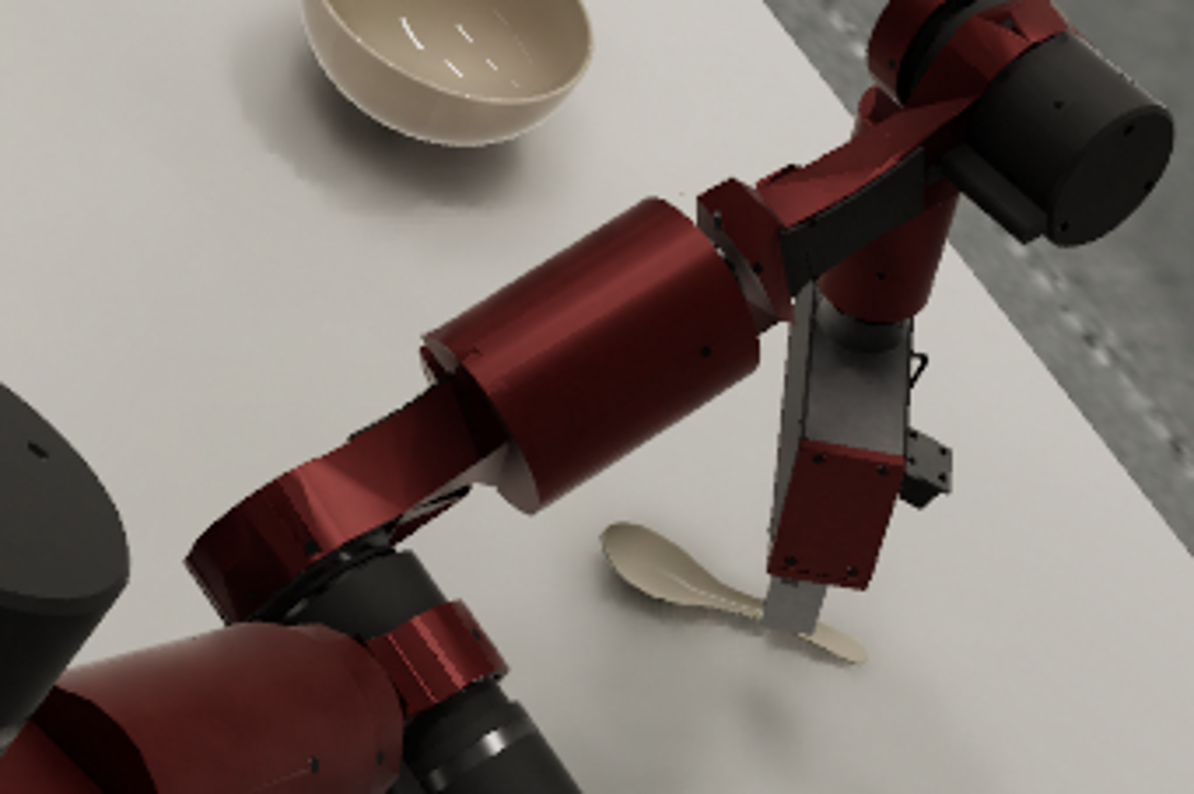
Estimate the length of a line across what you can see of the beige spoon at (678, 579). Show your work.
Actual size ≈ 6.9 cm
Opposite edges: (602, 531), (727, 611)
Size in the image = sqrt((727 - 602)^2 + (611 - 531)^2) = 148 px
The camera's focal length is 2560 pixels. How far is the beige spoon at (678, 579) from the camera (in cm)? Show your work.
Distance = focal length * actual size / size in the image = 2560 * 6.9 / 148 = 119.4 cm
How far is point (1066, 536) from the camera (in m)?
1.308
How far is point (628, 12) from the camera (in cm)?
142.9
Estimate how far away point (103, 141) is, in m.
1.206
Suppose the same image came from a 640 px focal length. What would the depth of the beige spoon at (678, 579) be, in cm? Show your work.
Distance = focal length * actual size / size in the image = 640 * 6.9 / 148 = 29.8 cm
